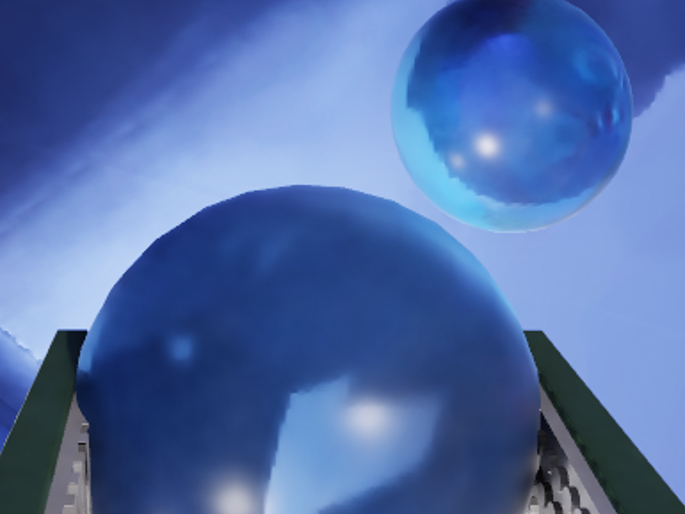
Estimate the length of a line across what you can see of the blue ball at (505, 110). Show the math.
Real size ~ 6.2 cm
Edges: (389, 110), (633, 110)
Size in pixels = 633 - 389 = 244 px
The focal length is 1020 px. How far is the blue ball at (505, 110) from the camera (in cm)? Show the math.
Depth = focal length * real size / size in pixels = 1020 * 6.2 / 244 = 25.9 cm
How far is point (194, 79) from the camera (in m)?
0.31
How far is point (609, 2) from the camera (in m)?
0.30
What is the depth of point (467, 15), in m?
0.27
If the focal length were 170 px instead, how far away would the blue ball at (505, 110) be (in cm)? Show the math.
Depth = focal length * real size / size in pixels = 170 * 6.2 / 244 = 4.3 cm
